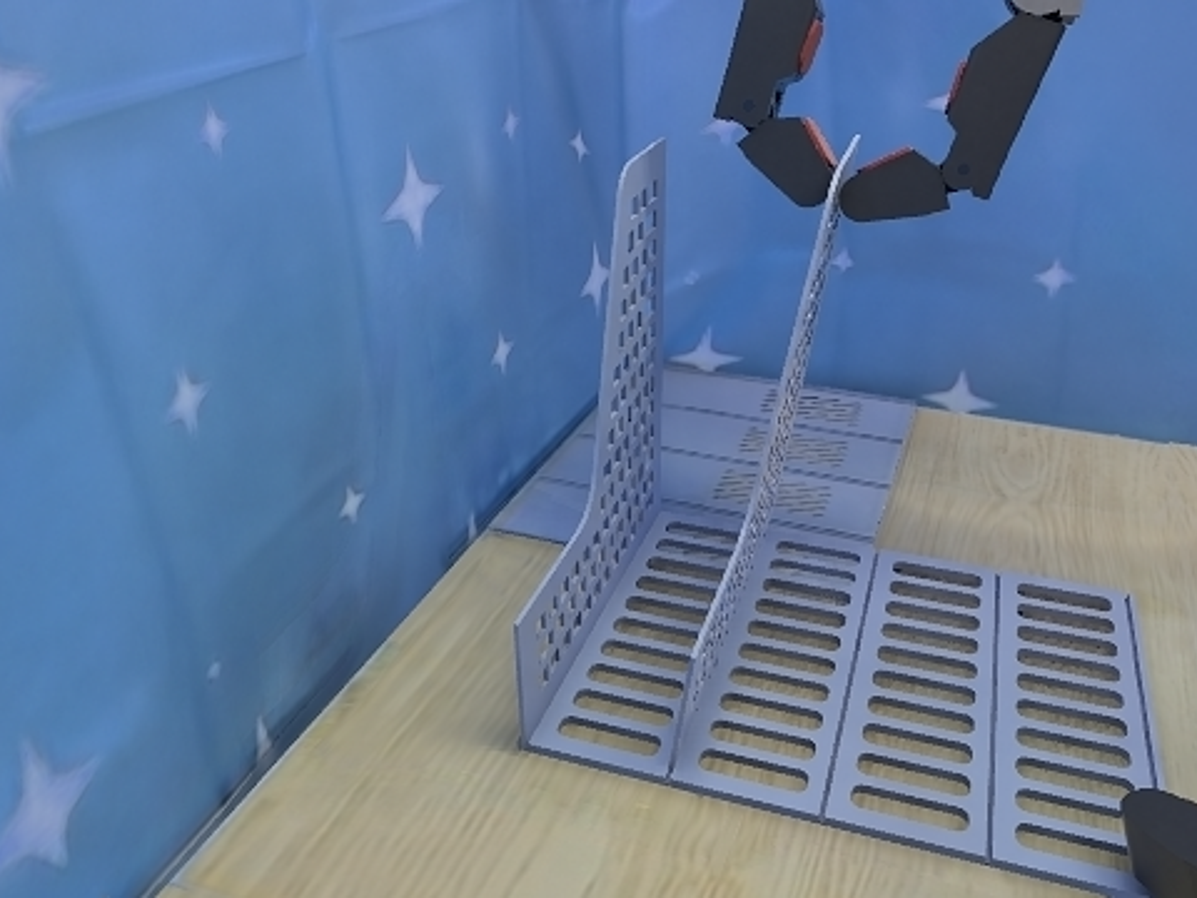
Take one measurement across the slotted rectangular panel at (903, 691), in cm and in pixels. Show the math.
Real size ≈ 32.5 cm
Opposite edges: (601, 616), (1159, 755)
Size in the image = √((1159 − 601)² + (755 − 616)²) = 575 px
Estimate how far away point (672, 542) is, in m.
0.747
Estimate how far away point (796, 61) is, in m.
0.549
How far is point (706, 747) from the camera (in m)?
0.569
